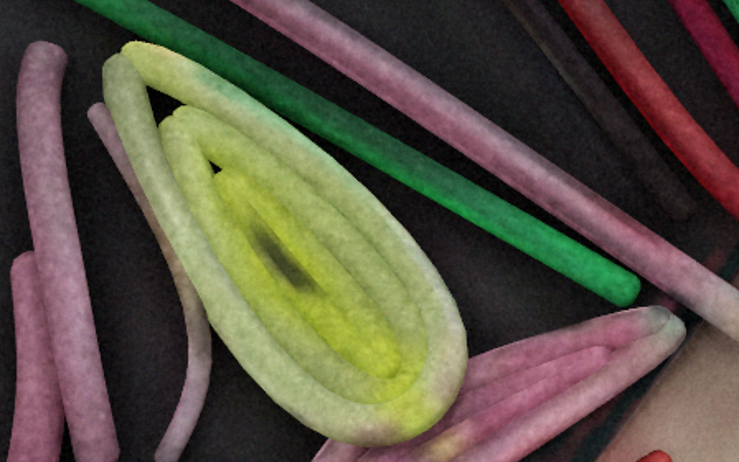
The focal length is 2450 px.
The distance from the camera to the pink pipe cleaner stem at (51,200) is 0.334 metres.
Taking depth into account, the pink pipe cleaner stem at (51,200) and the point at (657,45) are 0.092 metres apart.
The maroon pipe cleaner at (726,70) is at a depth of 0.353 metres.
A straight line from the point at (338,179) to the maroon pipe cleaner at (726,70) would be 0.059 metres long.
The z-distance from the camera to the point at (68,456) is 0.335 metres.
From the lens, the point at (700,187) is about 0.353 metres away.
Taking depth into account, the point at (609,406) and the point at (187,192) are 0.066 metres apart.
